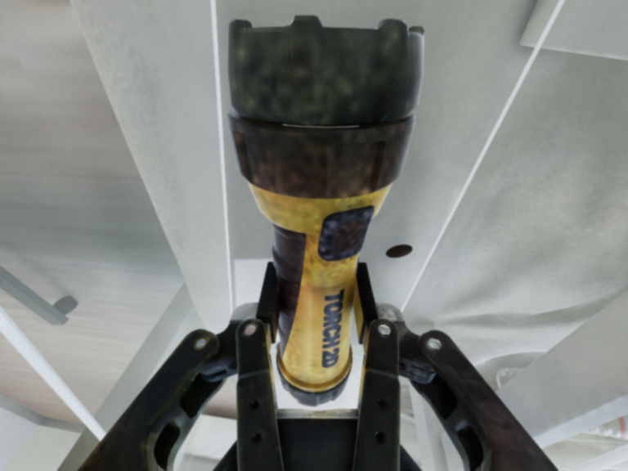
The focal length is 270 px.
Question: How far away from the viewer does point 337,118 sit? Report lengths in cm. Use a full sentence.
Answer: From the lens, point 337,118 is about 7.2 cm away.

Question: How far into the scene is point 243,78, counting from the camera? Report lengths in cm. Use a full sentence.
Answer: The range from the camera to point 243,78 is 7.1 cm.

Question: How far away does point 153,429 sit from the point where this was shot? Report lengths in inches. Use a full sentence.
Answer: The distance between the lens and point 153,429 is 3.3 in.

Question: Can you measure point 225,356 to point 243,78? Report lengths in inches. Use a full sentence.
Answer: distance from point 225,356 to point 243,78 is roughly 3.8 in

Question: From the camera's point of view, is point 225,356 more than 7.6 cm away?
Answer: Yes

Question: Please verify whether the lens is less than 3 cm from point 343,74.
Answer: No

